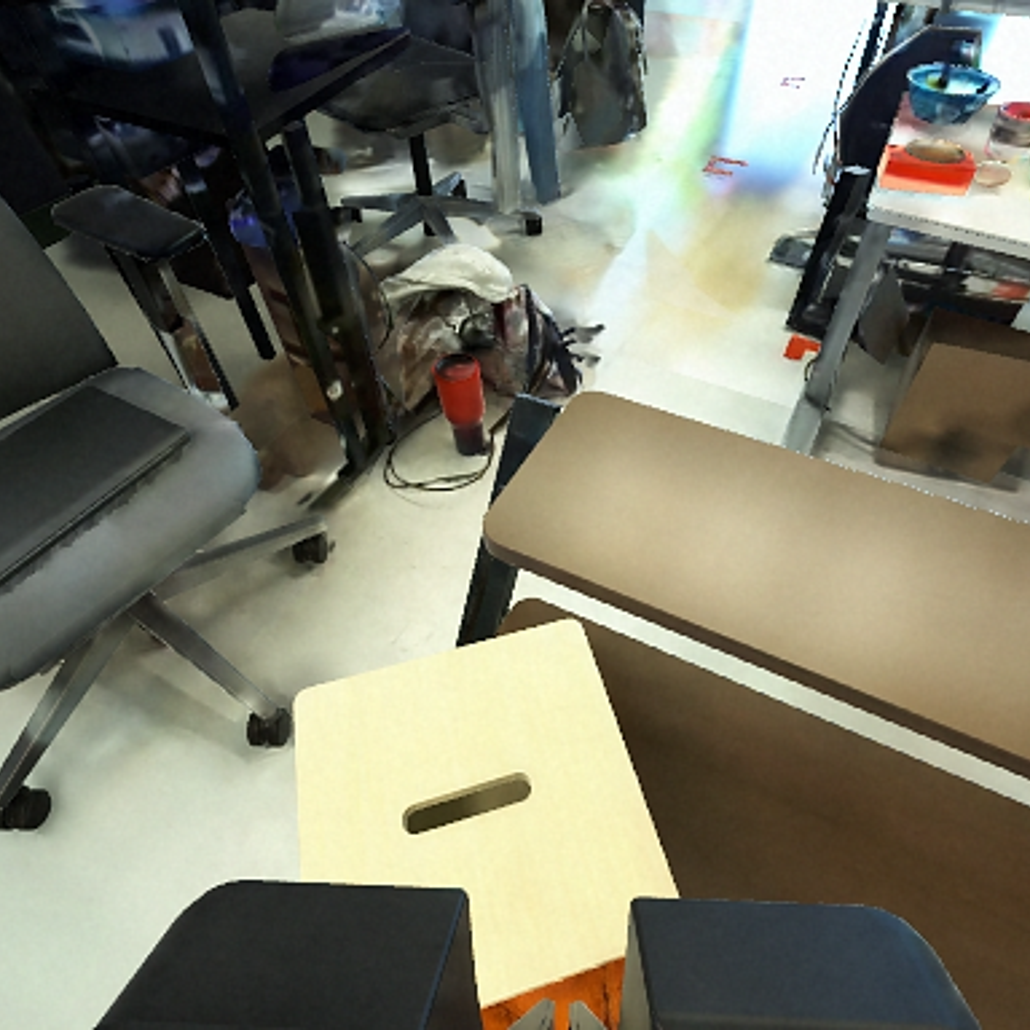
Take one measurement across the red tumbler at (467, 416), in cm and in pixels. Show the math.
True size ≈ 24.5 cm
Endpoints: (451, 354), (477, 455)
Size in the image = sqrt((477 - 451)^2 + (455 - 354)^2) = 104 px
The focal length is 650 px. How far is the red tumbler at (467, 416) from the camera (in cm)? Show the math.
Depth = focal length * true size / size in the image = 650 * 24.5 / 104 = 153.1 cm
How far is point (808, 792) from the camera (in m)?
0.398
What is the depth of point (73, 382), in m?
1.048
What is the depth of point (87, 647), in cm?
109.2
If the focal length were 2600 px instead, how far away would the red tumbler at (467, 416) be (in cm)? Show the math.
Depth = focal length * true size / size in the image = 2600 * 24.5 / 104 = 612.5 cm
